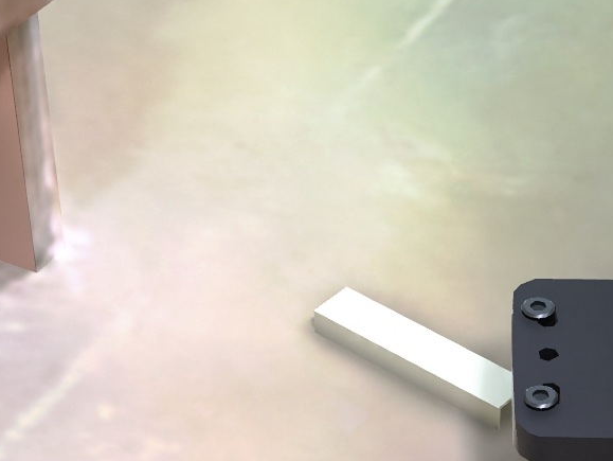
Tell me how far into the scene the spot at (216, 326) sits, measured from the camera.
75.9 cm
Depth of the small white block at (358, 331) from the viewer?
74.0 cm
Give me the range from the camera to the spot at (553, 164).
82.6 cm
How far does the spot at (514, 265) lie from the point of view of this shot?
78.0 cm
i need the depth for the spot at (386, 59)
88.5 cm
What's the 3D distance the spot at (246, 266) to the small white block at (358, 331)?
6.1 cm
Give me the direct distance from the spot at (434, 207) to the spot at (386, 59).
9.7 cm
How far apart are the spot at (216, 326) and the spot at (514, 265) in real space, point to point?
10.3 cm
